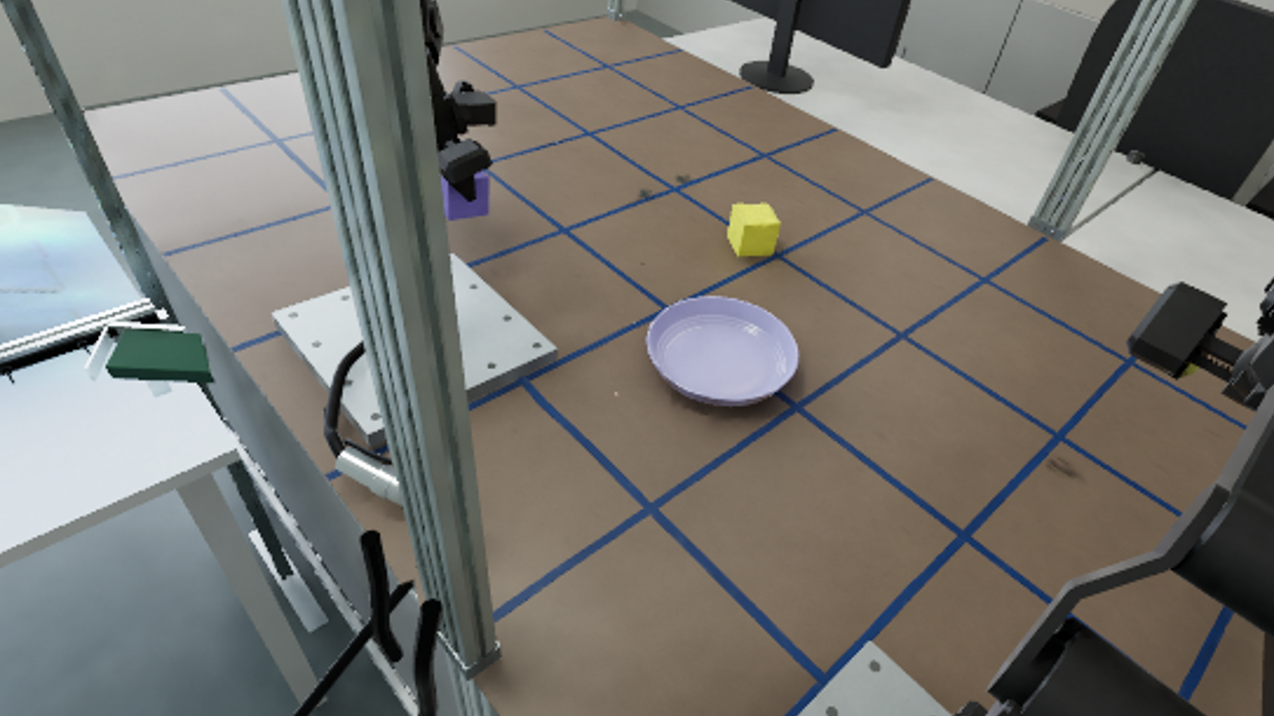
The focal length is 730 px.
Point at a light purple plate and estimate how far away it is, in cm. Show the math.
Location: (744, 341)
Edges: (648, 350), (797, 350)
Size in the image = 797 − 648 = 149 px
Real size ≈ 19.6 cm
Depth = focal length × real size ÷ size in the image = 730 × 19.6 ÷ 149 = 96.0 cm
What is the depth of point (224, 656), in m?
1.410
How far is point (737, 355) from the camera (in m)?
0.973
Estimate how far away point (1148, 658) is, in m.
0.726
